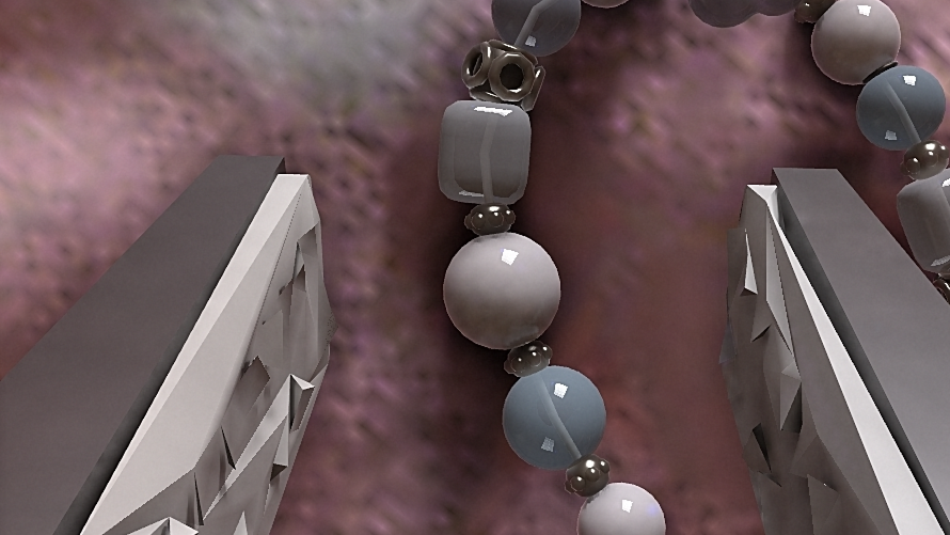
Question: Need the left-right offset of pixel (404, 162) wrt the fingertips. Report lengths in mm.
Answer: left by 11mm

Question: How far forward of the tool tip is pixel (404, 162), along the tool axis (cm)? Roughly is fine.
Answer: around 2cm

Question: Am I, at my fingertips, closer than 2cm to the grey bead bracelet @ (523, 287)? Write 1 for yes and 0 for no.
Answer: 1

